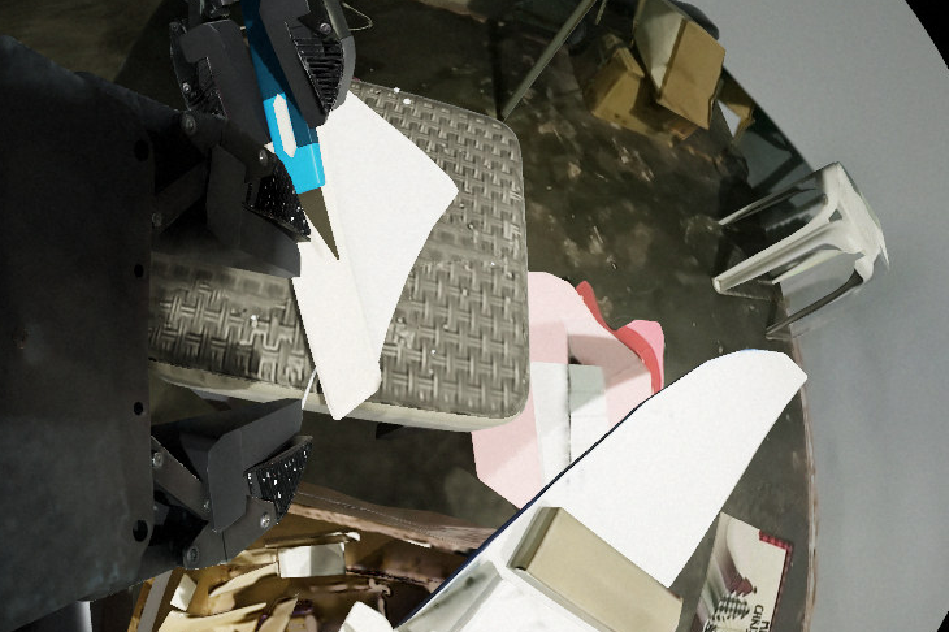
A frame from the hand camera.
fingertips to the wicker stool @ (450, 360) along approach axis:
0.150 metres
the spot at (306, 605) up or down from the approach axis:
down
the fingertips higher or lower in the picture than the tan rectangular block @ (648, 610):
higher
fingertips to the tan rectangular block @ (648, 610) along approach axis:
0.120 metres
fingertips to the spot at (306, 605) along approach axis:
0.116 metres
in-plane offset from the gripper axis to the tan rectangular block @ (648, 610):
0.212 metres right, then 0.218 metres down
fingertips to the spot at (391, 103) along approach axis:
0.195 metres
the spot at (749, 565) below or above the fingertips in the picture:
below
